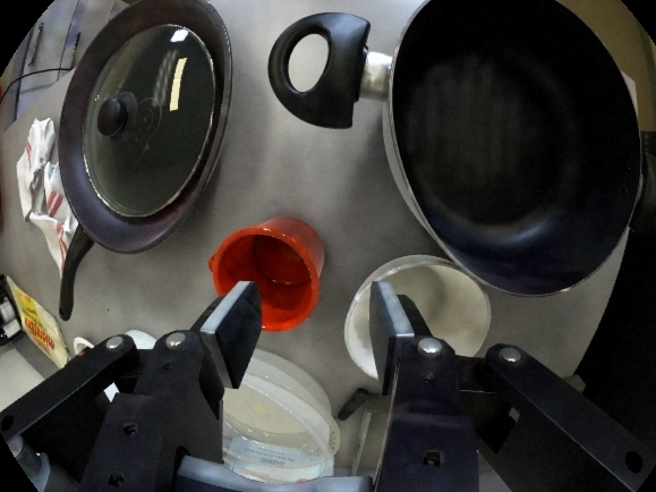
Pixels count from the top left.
The glass pot lid at pixel column 152, row 76 and the dark frying pan at pixel column 133, row 240: which one is nearer to the camera?
A: the dark frying pan
B: the glass pot lid
Answer: B
Find the real distance, not the image one, between the dark frying pan at pixel column 133, row 240 and the black pot at pixel column 536, row 124.
A: 18.8 inches
B: 6.9 inches
C: 31.3 inches
D: 11.4 inches
Answer: A
Please report the distance between the lens and the black pot at pixel column 536, row 124.
A: 3.1 inches
B: 7.8 inches
C: 4.9 inches
D: 2.0 inches
Answer: B
The clear plastic container at pixel column 273, row 372 is how far from the camera?
A: 32.2 inches
B: 11.0 inches
C: 18.8 inches
D: 55.1 inches
Answer: B
What's the camera's distance to pixel column 482, row 101?
A: 8.0 inches
B: 4.8 inches
Answer: A
Report the depth value at pixel column 367, row 184.
A: 9.8 inches
B: 5.4 inches
Answer: A
Check whether the distance from the camera to pixel column 359, row 397 is below 7 inches.
A: No
B: Yes
Answer: A
In this picture, how far from the camera is pixel column 325, row 197?
A: 20.2 inches
B: 5.0 inches
C: 10.1 inches
Answer: C
